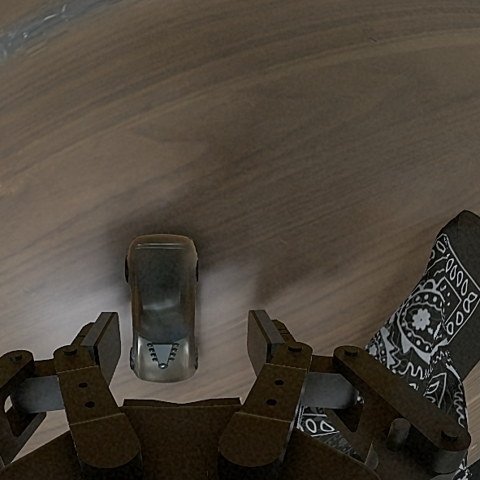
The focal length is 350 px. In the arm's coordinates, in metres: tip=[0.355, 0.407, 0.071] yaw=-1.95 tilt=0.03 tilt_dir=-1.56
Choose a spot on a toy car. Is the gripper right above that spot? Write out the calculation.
Toy car: at (162, 283)
Spot straight below the gripper: (183, 324)
Gap right in the picture: about -0.009 m
Gap up in the picture: about 0.021 m
Picture right, in the arm's axes = (cos(yaw), sin(yaw)) = (cos(-1.95), sin(-1.95)) = (-0.370, -0.929)
Picture up, in the arm's axes = (-sin(yaw), cos(yaw)) = (0.929, -0.370)
Move = gap right * picture right + gap up * picture up = -0.009 * (-0.370, -0.929) + 0.021 * (0.929, -0.370) = (0.023, 0.001) m
Target = tip + move = (0.355, 0.407) + (0.023, 0.001) = (0.378, 0.408) m
Distance to move = sqrt(0.023^2 + 0.001^2) = 0.023 m
Lined up (within 0.02 m)? 0.023 >= 0.02, so no
